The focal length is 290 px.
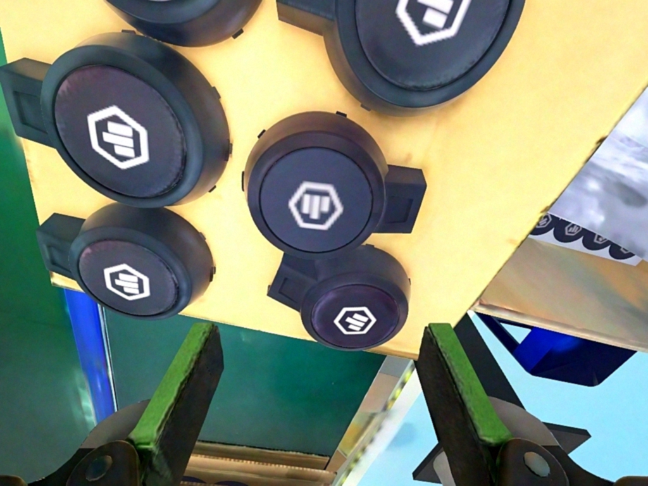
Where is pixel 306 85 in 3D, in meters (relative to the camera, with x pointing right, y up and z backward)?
(-0.010, 0.089, -0.163)

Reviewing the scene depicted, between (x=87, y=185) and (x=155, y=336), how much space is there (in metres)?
0.295

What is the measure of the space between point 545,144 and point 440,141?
66 mm

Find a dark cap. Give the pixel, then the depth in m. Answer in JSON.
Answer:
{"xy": [322, 211], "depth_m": 0.166}

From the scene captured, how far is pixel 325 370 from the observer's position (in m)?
0.448

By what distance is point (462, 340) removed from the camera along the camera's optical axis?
72.8 cm

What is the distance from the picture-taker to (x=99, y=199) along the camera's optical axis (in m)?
0.199

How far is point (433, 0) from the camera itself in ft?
0.387

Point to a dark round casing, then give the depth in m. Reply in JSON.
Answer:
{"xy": [375, 312], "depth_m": 0.209}

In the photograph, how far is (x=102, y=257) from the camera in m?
0.185

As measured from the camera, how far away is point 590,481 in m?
0.060

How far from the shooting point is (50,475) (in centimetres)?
6.1

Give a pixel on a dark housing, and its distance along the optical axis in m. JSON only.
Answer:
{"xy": [392, 184], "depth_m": 0.169}

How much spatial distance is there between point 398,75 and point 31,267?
472 millimetres

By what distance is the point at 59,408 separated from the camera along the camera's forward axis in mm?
504

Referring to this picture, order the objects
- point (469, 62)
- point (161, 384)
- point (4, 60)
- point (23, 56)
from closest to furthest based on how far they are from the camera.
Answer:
1. point (161, 384)
2. point (469, 62)
3. point (23, 56)
4. point (4, 60)

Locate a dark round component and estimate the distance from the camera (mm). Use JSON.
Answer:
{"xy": [169, 125], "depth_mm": 145}

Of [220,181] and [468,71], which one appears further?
[220,181]

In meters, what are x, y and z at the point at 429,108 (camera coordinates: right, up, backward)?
(0.056, 0.072, -0.153)

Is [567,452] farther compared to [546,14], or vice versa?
[567,452]

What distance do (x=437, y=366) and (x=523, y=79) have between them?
0.552 feet
